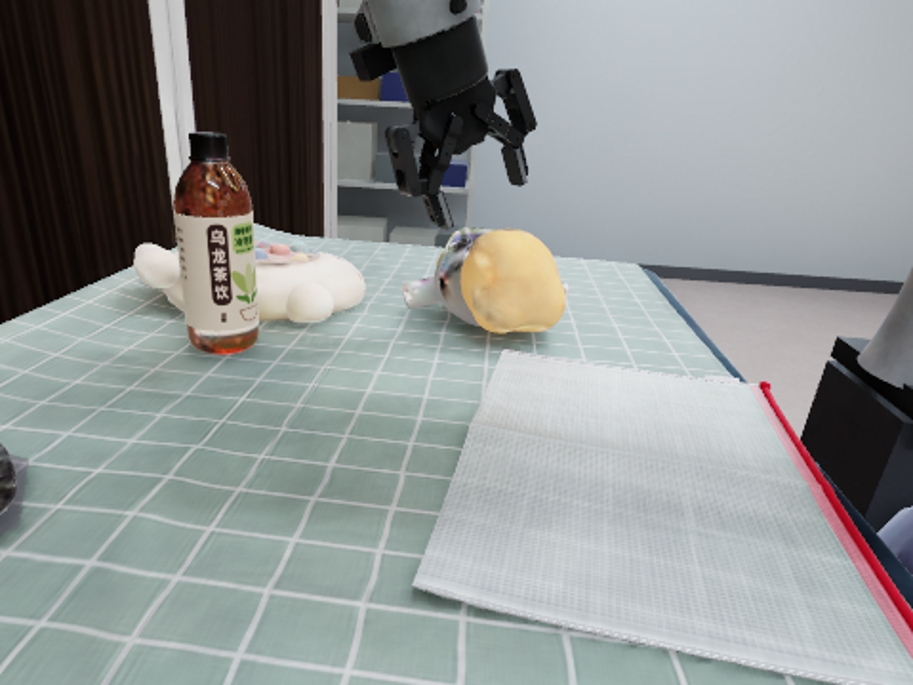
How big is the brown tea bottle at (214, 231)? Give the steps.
Actual size ≈ 16.4 cm
Endpoints: (210, 162), (222, 354)
Size in the image = √((222 - 210)² + (354 - 162)²) = 192 px
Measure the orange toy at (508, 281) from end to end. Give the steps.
Actual size ≈ 13.6 cm
Endpoints: (436, 261), (565, 297)
Size in the image = √((565 - 436)² + (297 - 261)²) = 134 px
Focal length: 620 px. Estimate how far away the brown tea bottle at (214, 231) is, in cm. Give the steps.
Depth = focal length · actual size / size in the image = 620 · 16.4 / 192 = 53.0 cm
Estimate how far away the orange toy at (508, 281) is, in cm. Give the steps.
Depth = focal length · actual size / size in the image = 620 · 13.6 / 134 = 62.9 cm
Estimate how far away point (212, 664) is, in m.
0.26
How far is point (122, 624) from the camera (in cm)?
27.7
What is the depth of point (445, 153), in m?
0.55
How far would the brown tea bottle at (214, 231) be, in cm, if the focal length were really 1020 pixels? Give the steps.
Depth = focal length · actual size / size in the image = 1020 · 16.4 / 192 = 87.1 cm
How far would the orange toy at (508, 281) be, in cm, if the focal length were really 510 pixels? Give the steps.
Depth = focal length · actual size / size in the image = 510 · 13.6 / 134 = 51.8 cm
